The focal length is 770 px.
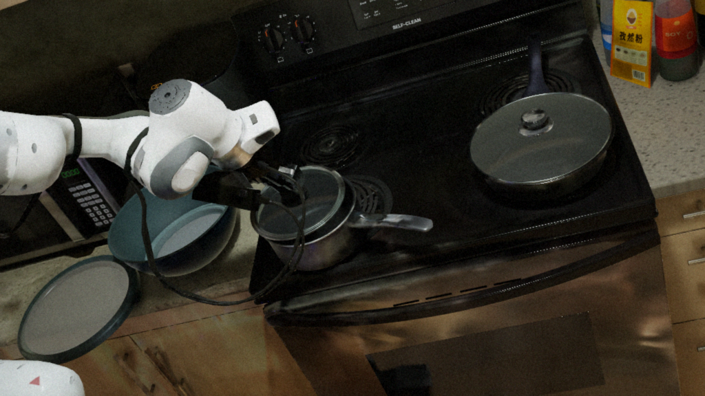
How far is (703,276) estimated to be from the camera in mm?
1583

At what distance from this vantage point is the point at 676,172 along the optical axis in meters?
1.400

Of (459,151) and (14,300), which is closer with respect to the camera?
(459,151)

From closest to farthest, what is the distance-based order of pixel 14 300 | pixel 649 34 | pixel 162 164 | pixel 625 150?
1. pixel 162 164
2. pixel 625 150
3. pixel 649 34
4. pixel 14 300

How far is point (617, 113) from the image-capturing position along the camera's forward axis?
148.1 centimetres

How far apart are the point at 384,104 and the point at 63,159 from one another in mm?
913

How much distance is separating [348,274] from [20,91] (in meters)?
1.147

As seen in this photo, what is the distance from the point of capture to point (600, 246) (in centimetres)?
137.2

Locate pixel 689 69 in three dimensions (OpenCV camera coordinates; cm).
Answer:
(68.3, -26.2, 156.0)

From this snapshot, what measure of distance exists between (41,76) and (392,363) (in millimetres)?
1182

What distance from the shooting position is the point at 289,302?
1.516 m

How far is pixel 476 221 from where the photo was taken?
1414mm

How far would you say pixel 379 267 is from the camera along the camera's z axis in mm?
1417

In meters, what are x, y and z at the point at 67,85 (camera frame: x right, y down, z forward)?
(-0.749, -0.296, 2.022)

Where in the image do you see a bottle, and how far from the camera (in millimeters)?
(675, 40), 1519 millimeters

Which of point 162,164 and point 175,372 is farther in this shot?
point 175,372

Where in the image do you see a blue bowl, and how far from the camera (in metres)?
[211,237], 1.567 metres

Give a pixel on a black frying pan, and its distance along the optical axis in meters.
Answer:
[509,192], 1.382 meters

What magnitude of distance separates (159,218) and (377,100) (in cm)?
58.0

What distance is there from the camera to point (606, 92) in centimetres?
153.9
